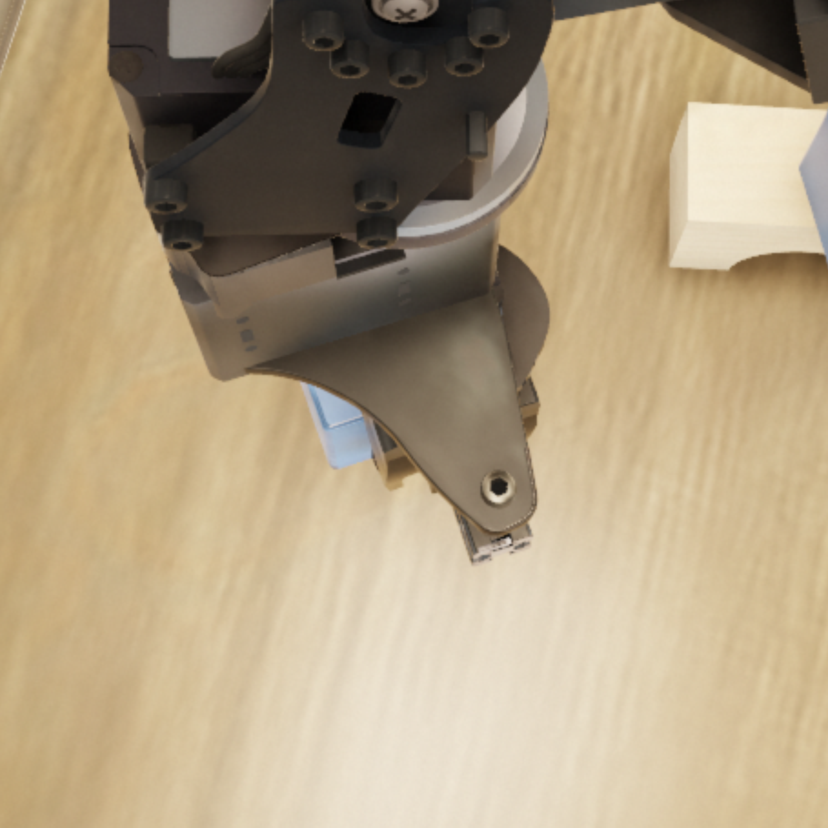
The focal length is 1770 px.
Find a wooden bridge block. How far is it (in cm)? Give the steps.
Location: (739, 177)
Edge pixels: (746, 258), (748, 105)
Size in pixels = √((748 − 746)² + (258 − 105)²) = 153 px
Actual size ≈ 3.6 cm
Depth = focal length × actual size ÷ size in pixels = 1770 × 3.6 ÷ 153 = 41.6 cm
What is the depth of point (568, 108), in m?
0.439
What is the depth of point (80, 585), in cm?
39.7
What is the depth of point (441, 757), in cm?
39.0
